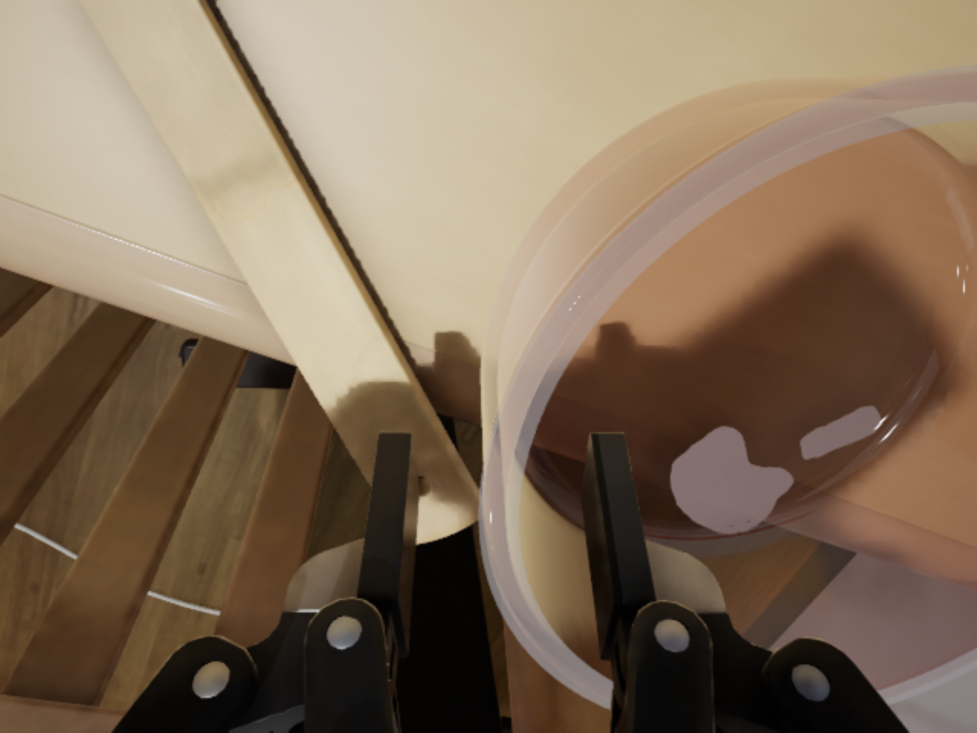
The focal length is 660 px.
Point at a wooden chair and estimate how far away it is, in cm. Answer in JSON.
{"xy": [103, 620], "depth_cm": 19.1}
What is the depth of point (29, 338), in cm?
96.1
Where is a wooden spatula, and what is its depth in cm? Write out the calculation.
Position in the image: (280, 220)
Edge pixels: (246, 279), (332, 228)
Size in pixels = √((332 - 246)² + (279 - 228)²) = 100 px
Actual size ≈ 2.4 cm
Distance from the camera = focal length × actual size / size in pixels = 660 × 2.4 / 100 = 15.8 cm
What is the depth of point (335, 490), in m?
1.150
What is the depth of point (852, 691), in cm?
9.3
